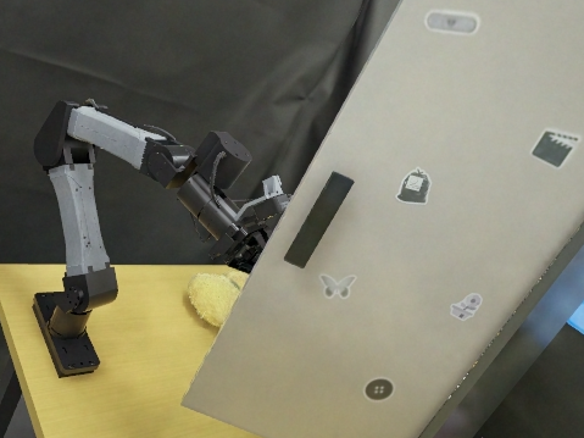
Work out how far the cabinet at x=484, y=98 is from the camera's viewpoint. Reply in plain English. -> From where the picture was taken, the cabinet at x=484, y=98 is about 636 mm away.
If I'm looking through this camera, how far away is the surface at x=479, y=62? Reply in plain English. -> The surface at x=479, y=62 appears at a camera distance of 618 mm.
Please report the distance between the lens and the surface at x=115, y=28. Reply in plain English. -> The surface at x=115, y=28 sits 1354 mm from the camera.
